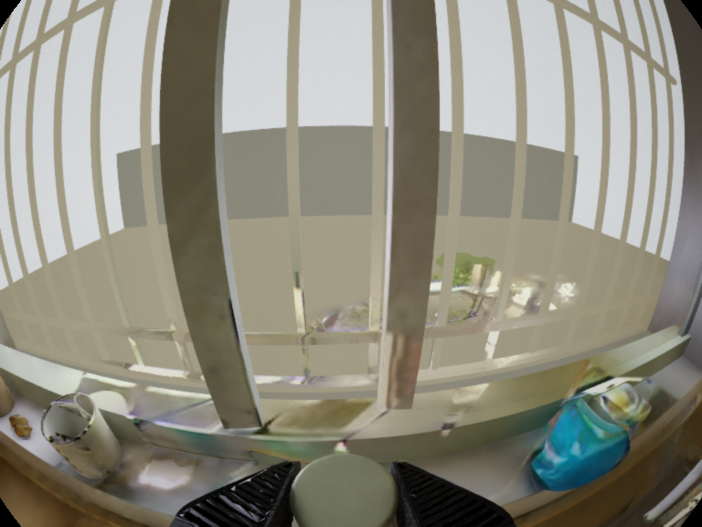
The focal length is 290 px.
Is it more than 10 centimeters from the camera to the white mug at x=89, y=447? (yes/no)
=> Yes.
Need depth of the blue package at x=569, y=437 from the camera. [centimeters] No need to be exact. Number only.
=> 23
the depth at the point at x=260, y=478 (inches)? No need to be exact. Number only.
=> 3
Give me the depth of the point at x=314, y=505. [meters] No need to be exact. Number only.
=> 0.07
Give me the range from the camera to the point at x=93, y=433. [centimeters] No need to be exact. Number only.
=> 21
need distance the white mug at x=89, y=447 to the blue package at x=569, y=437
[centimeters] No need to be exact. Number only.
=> 57
